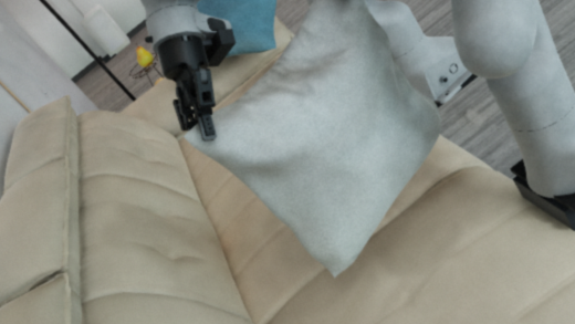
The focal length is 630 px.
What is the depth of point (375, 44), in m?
1.094
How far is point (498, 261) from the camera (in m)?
1.067
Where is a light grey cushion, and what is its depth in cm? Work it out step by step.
Location: (355, 100)
Edges: (264, 203), (394, 58)
Apparent size = √((394 − 264)² + (203 − 58)²) = 195 px
Real size ≈ 34.5 cm
Distance = focal length × real size ÷ apparent size = 630 × 34.5 ÷ 195 = 111.5 cm
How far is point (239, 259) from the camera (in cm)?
156.4
